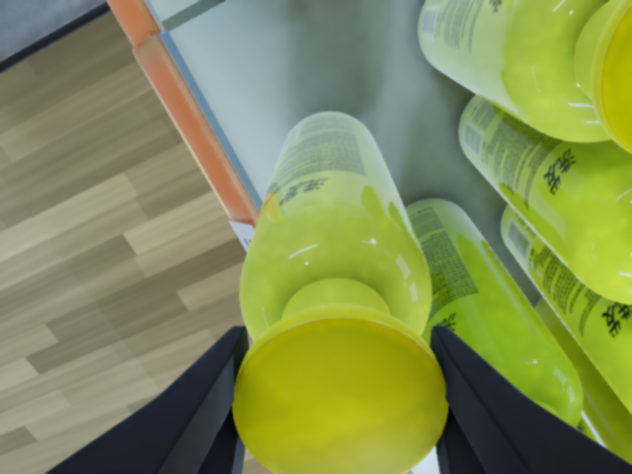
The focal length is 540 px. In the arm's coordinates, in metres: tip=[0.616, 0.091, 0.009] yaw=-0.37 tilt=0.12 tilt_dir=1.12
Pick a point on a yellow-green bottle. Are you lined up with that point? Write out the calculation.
Yellow-green bottle: pixel (358, 226)
Where the gripper would land: (337, 320)
Error right in the image ≈ 0.006 m
Error up in the image ≈ 0.021 m
Image right, in the arm's axes = (cos(yaw), sin(yaw)) = (cos(-0.37), sin(-0.37)) = (0.932, -0.362)
Image up, in the arm's axes = (-sin(yaw), cos(yaw)) = (0.362, 0.932)
Move = error right · image right + error up · image up = 0.006 · (0.932, -0.362) + 0.021 · (0.362, 0.932) = (0.013, 0.017) m
Goal = tip + move = (0.616, 0.091) + (0.013, 0.017) = (0.629, 0.108) m
Distance to move = √(0.013² + 0.017²) = 0.021 m
Lined up (within 0.02 m)? 0.021 ≥ 0.02, so no
